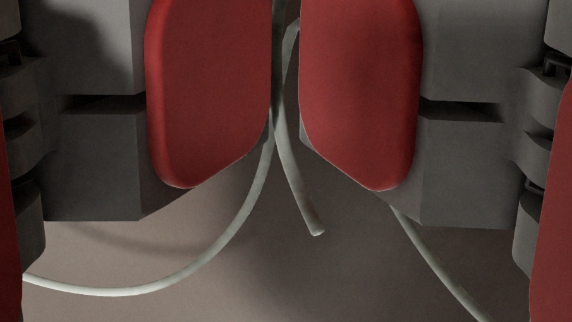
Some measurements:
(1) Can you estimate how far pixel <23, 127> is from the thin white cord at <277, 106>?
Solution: Approx. 53 mm
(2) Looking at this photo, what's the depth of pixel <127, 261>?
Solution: Approx. 286 mm
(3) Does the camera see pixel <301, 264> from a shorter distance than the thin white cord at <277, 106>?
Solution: No
